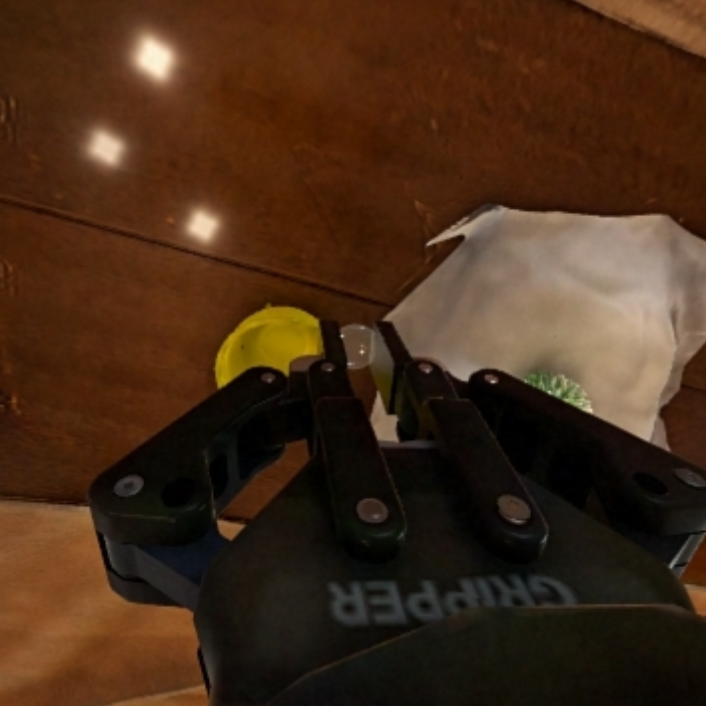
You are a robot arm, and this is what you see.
How far away does the spot at (x=453, y=274) sit from the point where this was shot, in centimetres?
Answer: 20.9
How far away does the spot at (x=252, y=561) sit from the point where this was shot, in centimetres?
Answer: 6.9
How far away does the spot at (x=100, y=136) sit from the point where this was shot, in centimetres?
Answer: 15.9
